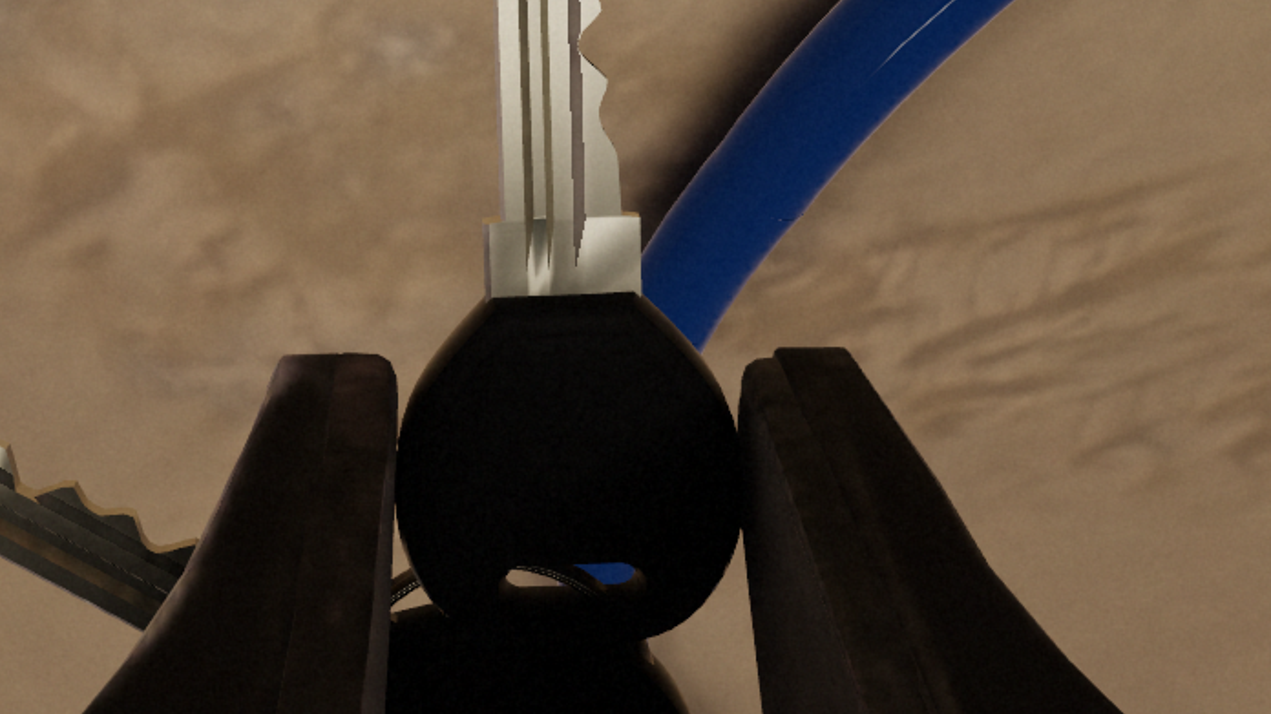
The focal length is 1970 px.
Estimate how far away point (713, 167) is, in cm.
22.1
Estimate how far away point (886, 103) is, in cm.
20.6
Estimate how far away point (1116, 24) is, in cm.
21.7
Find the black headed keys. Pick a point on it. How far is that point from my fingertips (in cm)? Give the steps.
Where the fingertips would meet: pixel (564, 540), depth ≈ 13.6 cm
Black headed keys: pixel (490, 687), depth ≈ 13.1 cm
Forward = object depth − fingertip depth = 13.1 − 13.6 = -0.5 cm
Right of the fingertips ≈ -0.5 cm
Down from the fingertips ≈ 0.9 cm
Distance = √(forward² + right² + down²) = √((-0.5)² + (-0.5)² + 0.9²) = 1.1 cm
